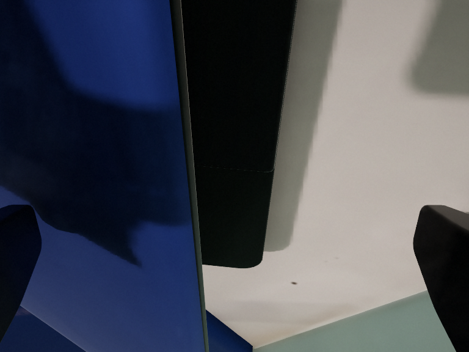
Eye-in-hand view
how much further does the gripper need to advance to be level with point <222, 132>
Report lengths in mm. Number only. 79
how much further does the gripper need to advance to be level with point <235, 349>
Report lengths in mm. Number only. 184
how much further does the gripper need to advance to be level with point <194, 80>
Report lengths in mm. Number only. 71
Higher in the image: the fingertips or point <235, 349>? the fingertips
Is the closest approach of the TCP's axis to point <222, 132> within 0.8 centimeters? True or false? false
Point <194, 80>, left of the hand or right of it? left
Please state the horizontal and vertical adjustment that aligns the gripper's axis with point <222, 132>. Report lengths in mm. 3 left / 20 down
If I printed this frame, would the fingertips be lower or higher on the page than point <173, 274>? higher
